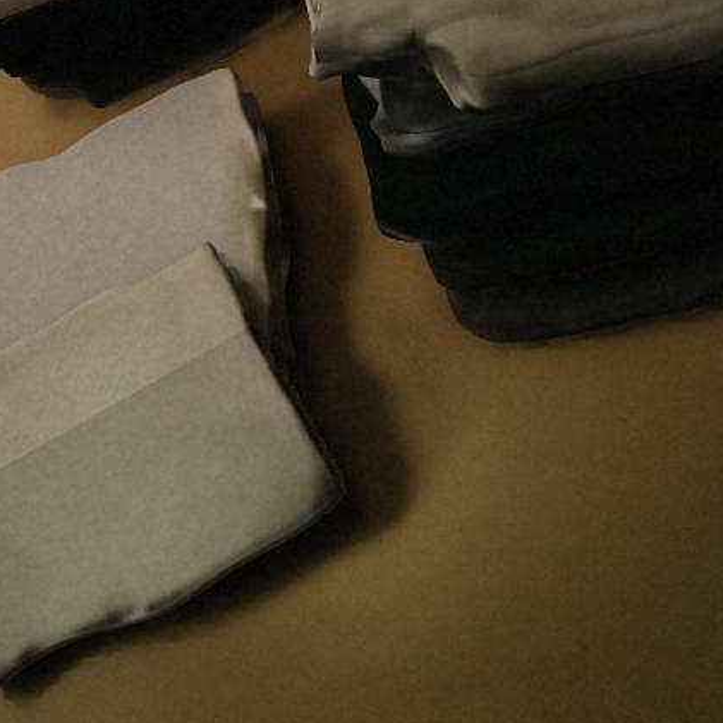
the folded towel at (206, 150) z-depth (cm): 36.6
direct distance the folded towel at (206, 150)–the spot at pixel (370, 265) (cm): 9.7
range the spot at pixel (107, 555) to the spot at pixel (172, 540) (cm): 2.8
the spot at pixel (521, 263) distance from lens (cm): 30.7
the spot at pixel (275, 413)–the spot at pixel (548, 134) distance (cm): 14.6
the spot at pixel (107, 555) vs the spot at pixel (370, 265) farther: spot at pixel (370, 265)
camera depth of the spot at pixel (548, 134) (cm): 28.8
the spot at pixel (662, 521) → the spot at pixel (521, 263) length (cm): 11.1
